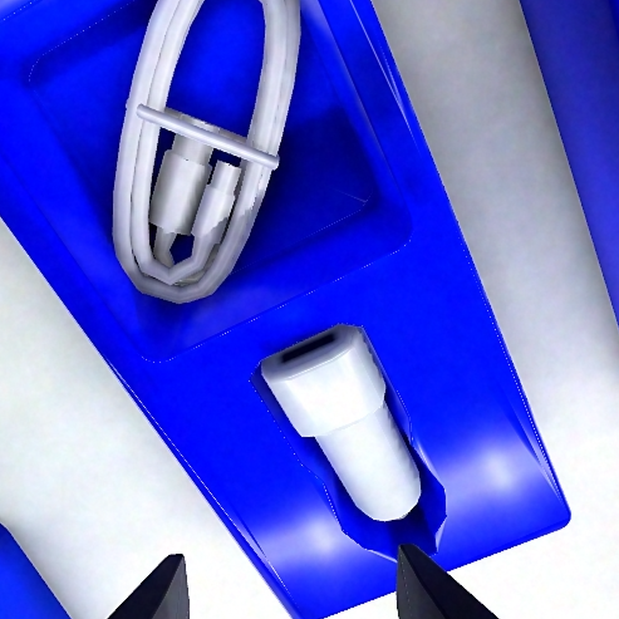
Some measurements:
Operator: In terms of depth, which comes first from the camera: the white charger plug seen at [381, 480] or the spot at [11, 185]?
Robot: The spot at [11, 185]
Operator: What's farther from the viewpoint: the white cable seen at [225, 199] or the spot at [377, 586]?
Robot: The spot at [377, 586]
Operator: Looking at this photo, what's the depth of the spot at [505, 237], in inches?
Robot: 5.9 in
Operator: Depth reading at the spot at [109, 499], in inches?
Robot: 6.9 in
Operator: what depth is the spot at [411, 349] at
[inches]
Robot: 4.9 in
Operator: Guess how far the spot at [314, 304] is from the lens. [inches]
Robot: 4.7 in
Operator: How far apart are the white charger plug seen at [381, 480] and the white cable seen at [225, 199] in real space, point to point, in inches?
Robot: 2.9 in
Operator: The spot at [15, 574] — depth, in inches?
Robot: 6.9 in
